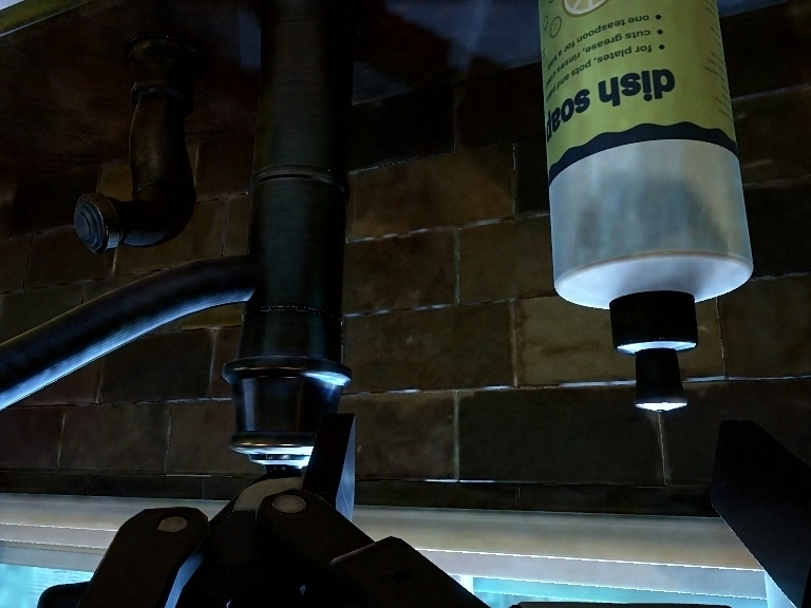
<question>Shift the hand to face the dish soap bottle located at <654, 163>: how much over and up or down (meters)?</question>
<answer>0.048 right / 0.065 up</answer>
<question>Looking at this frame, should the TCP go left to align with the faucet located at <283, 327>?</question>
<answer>Yes</answer>
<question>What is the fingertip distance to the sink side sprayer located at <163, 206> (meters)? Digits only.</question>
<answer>0.254</answer>
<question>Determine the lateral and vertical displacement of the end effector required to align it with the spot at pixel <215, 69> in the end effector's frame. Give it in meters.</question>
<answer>0.146 left / 0.112 up</answer>
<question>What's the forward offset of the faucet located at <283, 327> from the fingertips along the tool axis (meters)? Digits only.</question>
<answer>0.114</answer>
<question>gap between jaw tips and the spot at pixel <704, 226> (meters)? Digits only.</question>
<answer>0.091</answer>
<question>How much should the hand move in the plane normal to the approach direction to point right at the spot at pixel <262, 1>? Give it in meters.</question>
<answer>0.103 left / 0.138 up</answer>
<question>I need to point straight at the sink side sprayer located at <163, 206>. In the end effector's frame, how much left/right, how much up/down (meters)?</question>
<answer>0.159 left / 0.035 up</answer>
